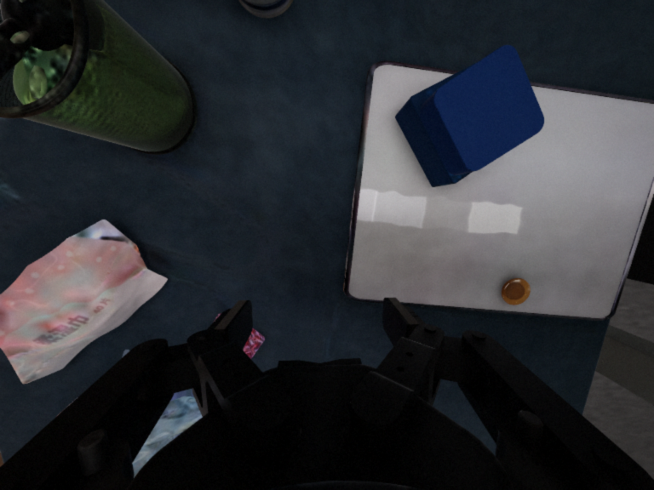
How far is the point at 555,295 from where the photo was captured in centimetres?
24.1

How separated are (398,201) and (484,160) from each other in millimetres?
76

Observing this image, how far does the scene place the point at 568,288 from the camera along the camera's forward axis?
9.45 inches

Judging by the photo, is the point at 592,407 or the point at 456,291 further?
the point at 592,407

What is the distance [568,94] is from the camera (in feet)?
0.676

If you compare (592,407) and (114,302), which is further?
(592,407)

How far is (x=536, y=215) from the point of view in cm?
22.5

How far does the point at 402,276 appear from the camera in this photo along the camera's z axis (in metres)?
0.231

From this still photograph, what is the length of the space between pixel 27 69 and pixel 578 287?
47.5 cm

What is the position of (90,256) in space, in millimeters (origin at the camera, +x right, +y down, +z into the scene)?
(-212, 10, 197)

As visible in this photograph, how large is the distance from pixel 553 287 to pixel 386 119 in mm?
254

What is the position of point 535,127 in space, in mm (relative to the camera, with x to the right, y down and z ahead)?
(145, -82, 154)

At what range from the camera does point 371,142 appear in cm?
20.8

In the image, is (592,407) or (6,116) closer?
(6,116)

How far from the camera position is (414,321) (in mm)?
110

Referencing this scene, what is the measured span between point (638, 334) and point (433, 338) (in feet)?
6.022

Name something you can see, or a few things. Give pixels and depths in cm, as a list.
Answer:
- green pen holder (140,108): 15.2 cm
- blue block (440,135): 16.2 cm

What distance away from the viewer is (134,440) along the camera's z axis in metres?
0.070
